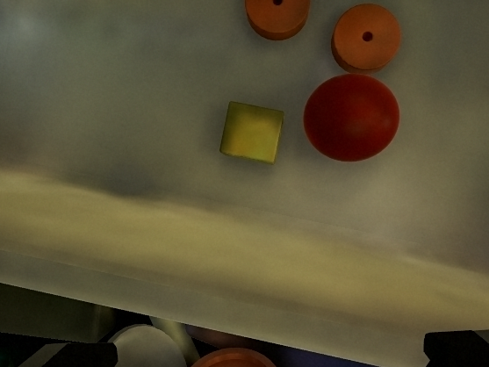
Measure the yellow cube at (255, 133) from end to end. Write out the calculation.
Actual size ≈ 3.0 cm
Opposite edges: (224, 127), (280, 138)
Apparent size = √((280 − 224)² + (138 − 127)²) = 57 px
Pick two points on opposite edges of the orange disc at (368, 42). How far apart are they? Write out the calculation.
Actual size ≈ 3.6 cm
Opposite edges: (341, 15), (388, 63)
Apparent size = √((388 − 341)² + (63 − 15)²) = 67 px
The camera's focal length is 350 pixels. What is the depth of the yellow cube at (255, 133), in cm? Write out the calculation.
Distance = focal length × actual size ÷ apparent size = 350 × 3.0 ÷ 57 = 18.4 cm
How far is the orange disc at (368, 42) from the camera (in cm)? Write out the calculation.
Distance = focal length × actual size ÷ apparent size = 350 × 3.6 ÷ 67 = 18.8 cm
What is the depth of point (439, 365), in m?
0.075
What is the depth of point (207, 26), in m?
0.202
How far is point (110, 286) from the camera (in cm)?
10.7
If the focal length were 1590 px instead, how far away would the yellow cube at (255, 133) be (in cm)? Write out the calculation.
Distance = focal length × actual size ÷ apparent size = 1590 × 3.0 ÷ 57 = 83.7 cm
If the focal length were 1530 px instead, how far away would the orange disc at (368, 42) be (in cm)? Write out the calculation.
Distance = focal length × actual size ÷ apparent size = 1530 × 3.6 ÷ 67 = 82.2 cm
